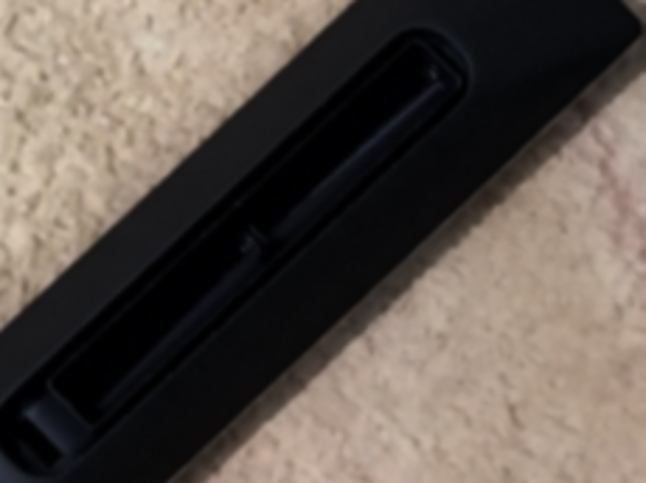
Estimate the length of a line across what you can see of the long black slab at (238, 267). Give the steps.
Physical span ≈ 4.4 cm
Endpoints: (158, 182), (314, 348)
Span in pixels = √((314 - 158)² + (348 - 182)²) = 228 px
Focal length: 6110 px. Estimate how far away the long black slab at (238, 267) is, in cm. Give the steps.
Distance = focal length × physical span / span in pixels = 6110 × 4.4 / 228 = 117.9 cm
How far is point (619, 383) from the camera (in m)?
1.172
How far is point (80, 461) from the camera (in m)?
1.161
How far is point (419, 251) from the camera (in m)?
1.183
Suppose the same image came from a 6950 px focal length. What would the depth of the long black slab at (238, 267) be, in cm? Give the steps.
Distance = focal length × physical span / span in pixels = 6950 × 4.4 / 228 = 134.1 cm
